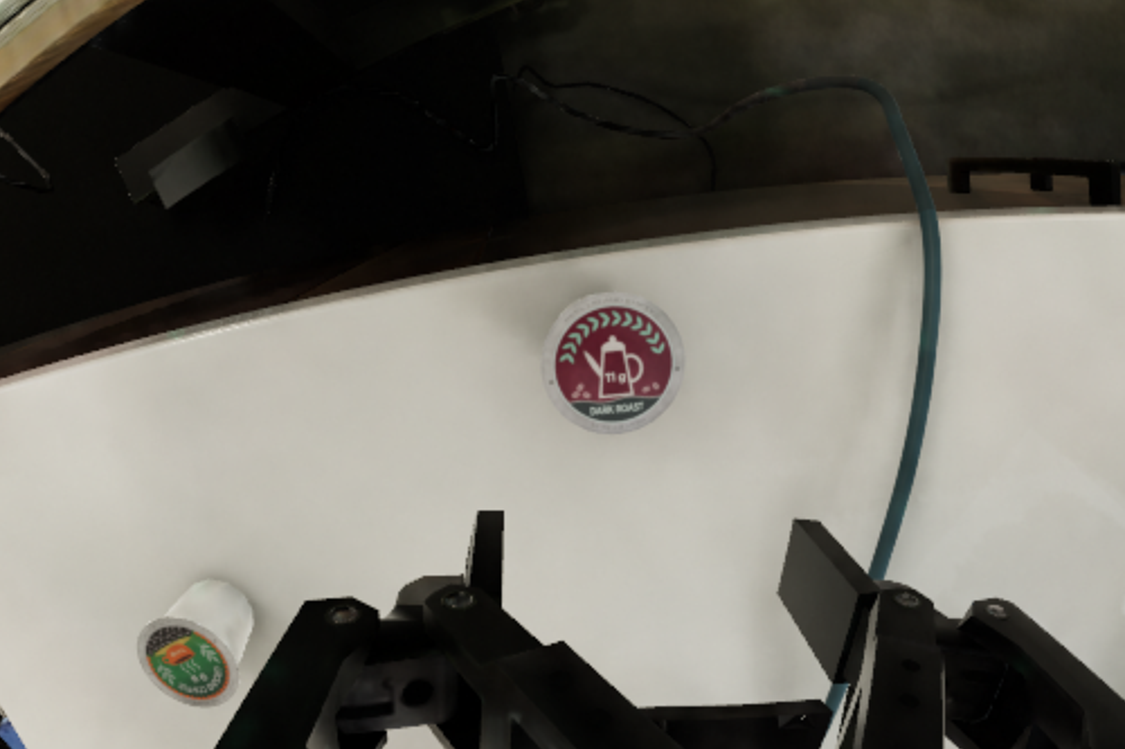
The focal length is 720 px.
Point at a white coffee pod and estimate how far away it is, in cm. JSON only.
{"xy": [595, 361], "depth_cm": 24.2}
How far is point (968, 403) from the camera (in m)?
0.294
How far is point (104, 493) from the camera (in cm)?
31.2
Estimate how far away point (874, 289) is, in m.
0.277
